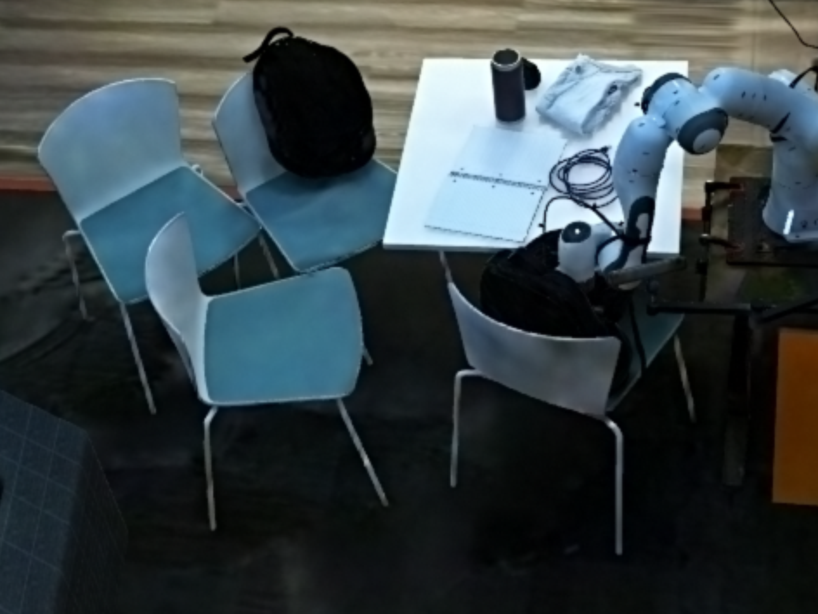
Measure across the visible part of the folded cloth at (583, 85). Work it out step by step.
True span ≈ 17.0 cm
Endpoints: (564, 69), (611, 108)
Span in pixels = √((611 − 564)² + (108 − 69)²) = 61 px
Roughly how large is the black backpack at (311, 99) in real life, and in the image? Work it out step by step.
True span ≈ 44.2 cm
Endpoints: (290, 31), (336, 176)
Span in pixels = √((336 − 290)² + (176 − 31)²) = 152 px
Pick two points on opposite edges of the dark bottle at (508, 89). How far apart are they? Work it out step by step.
True span ≈ 21.9 cm
Endpoints: (505, 48), (511, 126)
Span in pixels = √((511 − 505)² + (126 − 48)²) = 78 px
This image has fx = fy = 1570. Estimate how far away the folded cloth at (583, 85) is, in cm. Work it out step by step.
Distance = focal length × true span ÷ span in pixels = 1570 × 17.0 ÷ 61 = 437.5 cm
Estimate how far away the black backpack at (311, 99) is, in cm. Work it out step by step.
Distance = focal length × true span ÷ span in pixels = 1570 × 44.2 ÷ 152 = 456.5 cm
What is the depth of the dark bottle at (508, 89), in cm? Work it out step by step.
Distance = focal length × true span ÷ span in pixels = 1570 × 21.9 ÷ 78 = 440.8 cm
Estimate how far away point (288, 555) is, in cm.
430.3
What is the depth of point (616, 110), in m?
4.341
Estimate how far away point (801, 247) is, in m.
3.816
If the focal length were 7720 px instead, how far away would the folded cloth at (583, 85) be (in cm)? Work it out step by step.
Distance = focal length × true span ÷ span in pixels = 7720 × 17.0 ÷ 61 = 2151.5 cm
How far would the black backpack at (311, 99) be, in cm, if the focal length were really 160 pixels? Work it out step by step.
Distance = focal length × true span ÷ span in pixels = 160 × 44.2 ÷ 152 = 46.5 cm
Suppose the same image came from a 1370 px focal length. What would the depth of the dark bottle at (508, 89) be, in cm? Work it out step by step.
Distance = focal length × true span ÷ span in pixels = 1370 × 21.9 ÷ 78 = 384.7 cm
